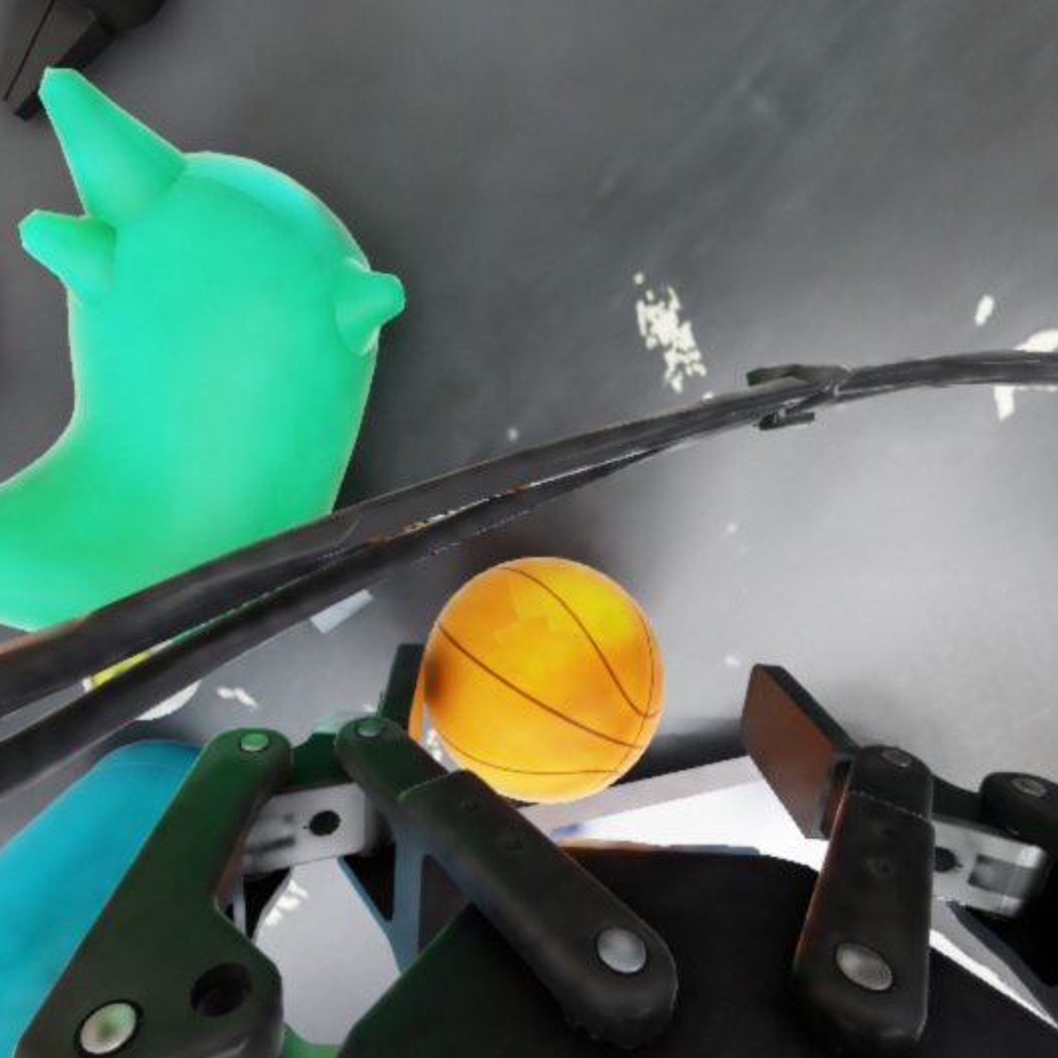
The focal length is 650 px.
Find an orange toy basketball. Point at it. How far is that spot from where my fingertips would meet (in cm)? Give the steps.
Where the fingertips would meet: at (580, 672), depth ≈ 17.1 cm
Orange toy basketball: at (562, 642), depth ≈ 14.4 cm
Ahead = object depth - fingertip depth = 14.4 - 17.1 = -2.7 cm
Right of the fingertips ≈ -0.8 cm
Down from the fingertips ≈ -1.1 cm
Straight-line distance = √(ahead² + right² + down²) = √((-2.7)² + (-0.8)² + (-1.1)²) = 3.0 cm
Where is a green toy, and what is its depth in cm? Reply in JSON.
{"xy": [226, 294], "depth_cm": 11.4}
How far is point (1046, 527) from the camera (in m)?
0.198
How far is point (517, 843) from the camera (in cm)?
8.4
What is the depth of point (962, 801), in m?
0.114
